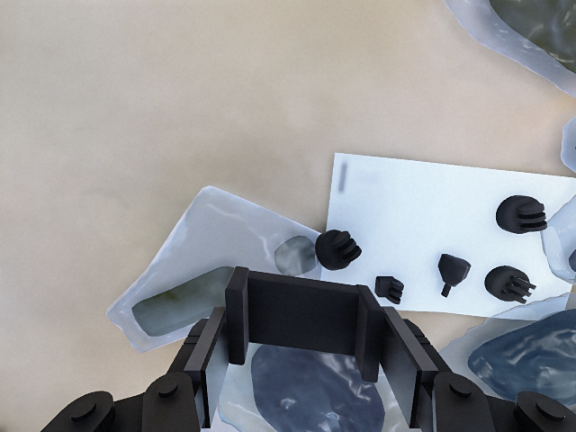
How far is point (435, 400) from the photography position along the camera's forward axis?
0.066 m

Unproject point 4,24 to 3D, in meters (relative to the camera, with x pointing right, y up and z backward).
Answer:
(-0.174, 0.117, -0.157)

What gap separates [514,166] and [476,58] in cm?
7.9

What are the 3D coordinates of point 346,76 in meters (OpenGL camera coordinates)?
(0.038, 0.091, -0.167)

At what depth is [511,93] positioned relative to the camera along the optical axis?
0.564 ft

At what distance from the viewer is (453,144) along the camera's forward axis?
6.99 inches

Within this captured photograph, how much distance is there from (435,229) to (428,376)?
0.432 ft

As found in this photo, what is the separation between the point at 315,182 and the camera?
0.592 feet

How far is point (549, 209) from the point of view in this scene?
184 millimetres

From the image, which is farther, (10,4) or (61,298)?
(61,298)

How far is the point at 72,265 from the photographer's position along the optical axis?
0.617 ft

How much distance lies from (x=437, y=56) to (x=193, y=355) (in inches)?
8.40

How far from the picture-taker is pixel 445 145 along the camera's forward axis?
17.8 cm

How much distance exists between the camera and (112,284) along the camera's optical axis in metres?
0.192

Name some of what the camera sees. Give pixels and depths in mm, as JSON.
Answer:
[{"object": "small black mount", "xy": [384, 291], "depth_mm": 185}, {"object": "round black knob", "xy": [522, 211], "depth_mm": 169}, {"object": "small black thumb screw", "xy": [452, 265], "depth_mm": 175}]

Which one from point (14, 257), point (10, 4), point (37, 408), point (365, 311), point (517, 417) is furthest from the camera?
point (37, 408)

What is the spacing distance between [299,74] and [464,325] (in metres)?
0.228

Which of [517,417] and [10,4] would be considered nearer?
[517,417]
